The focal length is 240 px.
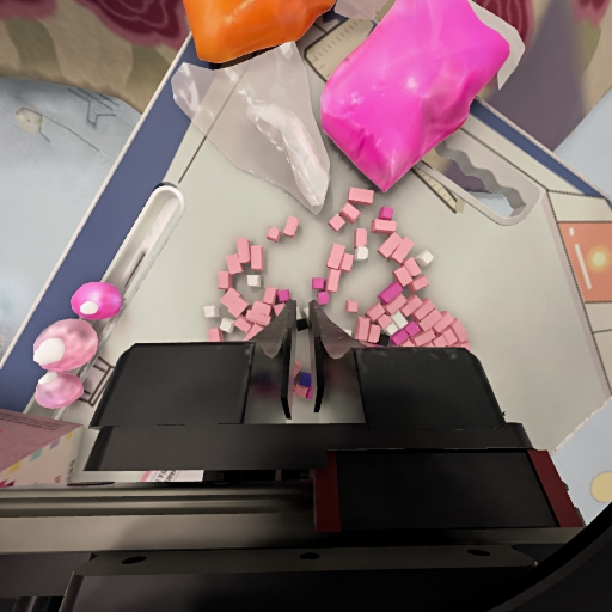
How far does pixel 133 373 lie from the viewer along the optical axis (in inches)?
1.34

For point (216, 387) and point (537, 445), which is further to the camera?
point (537, 445)

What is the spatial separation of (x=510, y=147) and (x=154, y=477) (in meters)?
0.354

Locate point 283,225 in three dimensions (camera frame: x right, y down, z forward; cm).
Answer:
(-1.6, -5.7, 16.9)

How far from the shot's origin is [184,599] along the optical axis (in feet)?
0.075

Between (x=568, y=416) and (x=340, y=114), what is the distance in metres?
0.279

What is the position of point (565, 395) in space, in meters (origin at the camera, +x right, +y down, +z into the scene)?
(0.203, 0.070, 0.185)

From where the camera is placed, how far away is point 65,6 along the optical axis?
0.311 m

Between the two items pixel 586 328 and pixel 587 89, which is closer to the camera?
pixel 586 328

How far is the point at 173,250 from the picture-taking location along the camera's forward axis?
6.60 inches

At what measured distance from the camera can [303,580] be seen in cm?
2.4

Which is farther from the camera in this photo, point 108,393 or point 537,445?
point 537,445

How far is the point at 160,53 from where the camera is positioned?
36.1cm

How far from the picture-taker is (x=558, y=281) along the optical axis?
178 millimetres

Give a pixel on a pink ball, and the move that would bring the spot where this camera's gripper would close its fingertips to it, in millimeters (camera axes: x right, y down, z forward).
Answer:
[63, 391], offset (-158, 61, 11)

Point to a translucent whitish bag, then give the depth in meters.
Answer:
[271,132], 0.144 meters

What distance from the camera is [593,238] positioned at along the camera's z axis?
0.177 m

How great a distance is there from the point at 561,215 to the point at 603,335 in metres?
0.098

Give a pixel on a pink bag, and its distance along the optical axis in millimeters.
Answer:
(423, 75), 140 millimeters

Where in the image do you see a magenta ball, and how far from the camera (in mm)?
(105, 297), 156 mm

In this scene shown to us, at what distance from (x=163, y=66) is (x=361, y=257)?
47.9 cm
